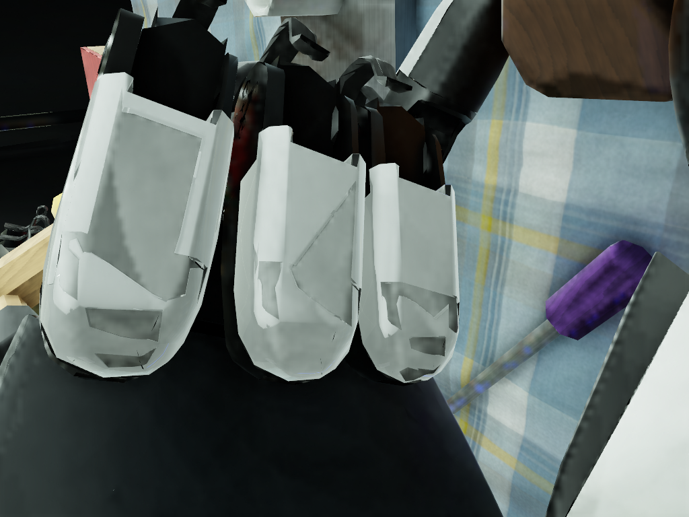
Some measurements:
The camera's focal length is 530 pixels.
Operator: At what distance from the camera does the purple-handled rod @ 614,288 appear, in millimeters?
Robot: 161
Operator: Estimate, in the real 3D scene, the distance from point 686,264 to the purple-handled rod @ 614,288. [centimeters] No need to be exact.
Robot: 2
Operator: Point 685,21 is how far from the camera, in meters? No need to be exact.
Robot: 0.07
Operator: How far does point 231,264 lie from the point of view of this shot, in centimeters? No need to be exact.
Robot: 7
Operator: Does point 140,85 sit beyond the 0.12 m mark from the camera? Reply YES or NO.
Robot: NO.
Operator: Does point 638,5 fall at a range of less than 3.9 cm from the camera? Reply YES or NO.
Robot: NO.
